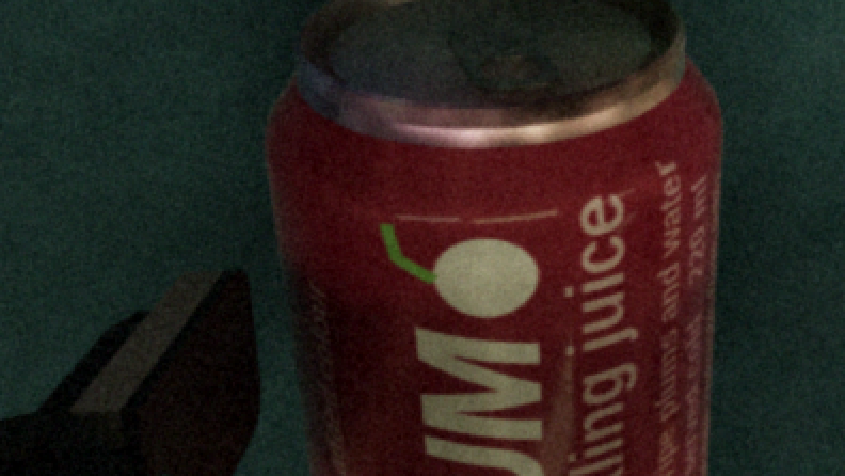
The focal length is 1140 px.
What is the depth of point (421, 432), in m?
0.14
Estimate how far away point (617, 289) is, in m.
0.14
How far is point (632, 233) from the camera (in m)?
0.13
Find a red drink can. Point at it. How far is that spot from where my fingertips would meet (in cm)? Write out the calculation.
Where the fingertips would meet: at (586, 312), depth ≈ 15.2 cm
Red drink can: at (483, 351), depth ≈ 13.4 cm
Forward = object depth - fingertip depth = 13.4 - 15.2 = -1.8 cm
Right of the fingertips ≈ -1.2 cm
Down from the fingertips ≈ 0.2 cm
Distance = √(forward² + right² + down²) = √((-1.8)² + (-1.2)² + 0.2²) = 2.2 cm
